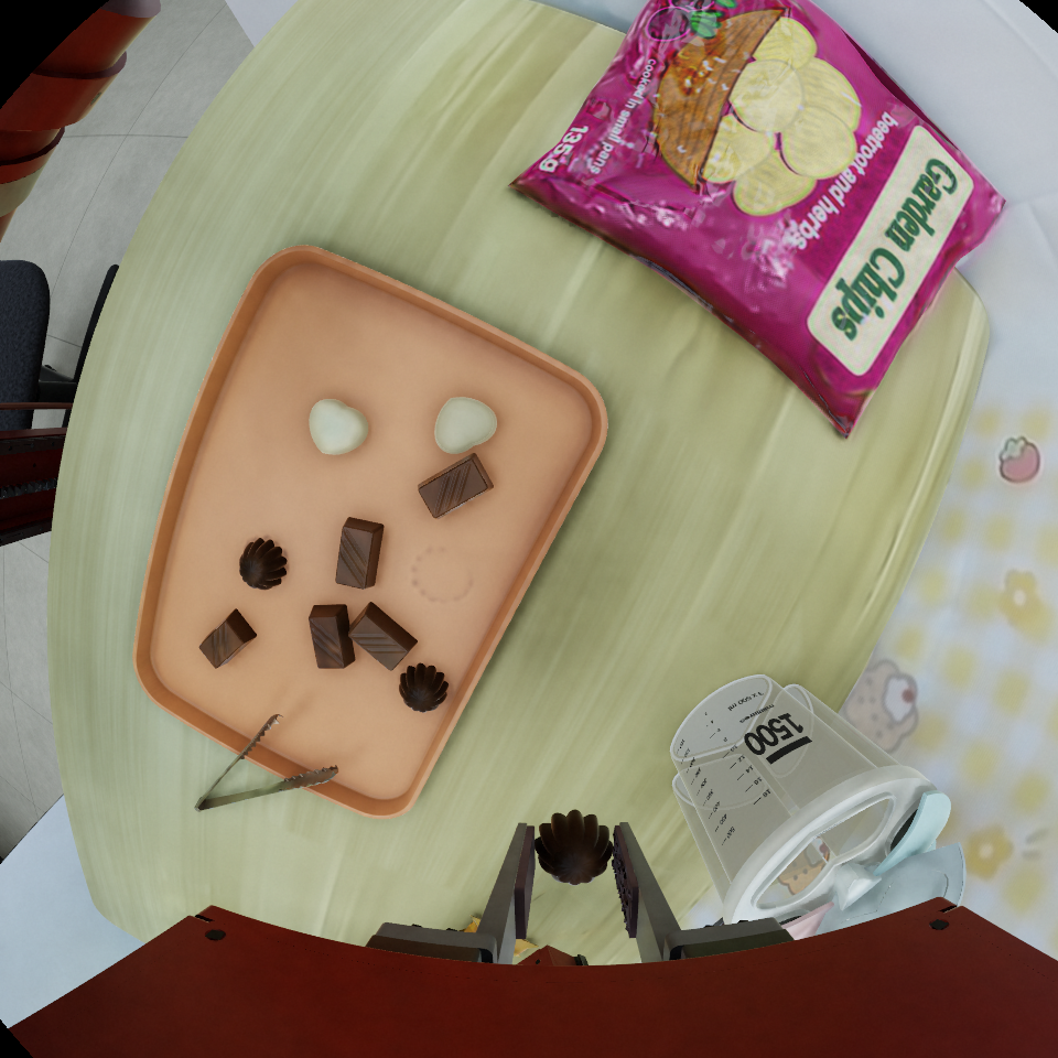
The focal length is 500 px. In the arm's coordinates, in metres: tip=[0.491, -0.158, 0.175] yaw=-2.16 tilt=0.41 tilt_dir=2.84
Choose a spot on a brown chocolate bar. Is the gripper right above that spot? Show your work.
Brown chocolate bar: pixel (218, 643)
Going straight down, the gripper lands at: (543, 690)
Offset right in the picture ≈ -0.201 m
Offset up in the picture ≈ 0.043 m
Picture right, in the arm's axes = (cos(yaw), sin(yaw)) = (cos(-2.16), sin(-2.16)) = (-0.556, -0.831)
Picture up, in the arm's axes = (-sin(yaw), cos(yaw)) = (0.831, -0.556)
Move = offset right × picture right + offset up × picture up = -0.201 × (-0.556, -0.831) + 0.043 × (0.831, -0.556) = (0.147, 0.143) m
New position = tip + move = (0.491, -0.158) + (0.147, 0.143) = (0.638, -0.015) m
Distance to move = √(0.147² + 0.143²) = 0.205 m
Lined up (within 0.02 m)? 0.205 ≥ 0.02, so no
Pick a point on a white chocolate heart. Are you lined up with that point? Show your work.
White chocolate heart: pixel (452, 429)
Going straight down, the gripper lands at: (543, 690)
Offset right in the picture ≈ -0.045 m
Offset up in the picture ≈ 0.157 m
Picture right, in the arm's axes = (cos(yaw), sin(yaw)) = (cos(-2.16), sin(-2.16)) = (-0.556, -0.831)
Picture up, in the arm's axes = (-sin(yaw), cos(yaw)) = (0.831, -0.556)
Move = offset right × picture right + offset up × picture up = -0.045 × (-0.556, -0.831) + 0.157 × (0.831, -0.556) = (0.155, -0.050) m
New position = tip + move = (0.491, -0.158) + (0.155, -0.050) = (0.646, -0.208) m
Distance to move = √(0.155² + (-0.050)²) = 0.163 m
Lined up (within 0.02 m)? 0.163 ≥ 0.02, so no
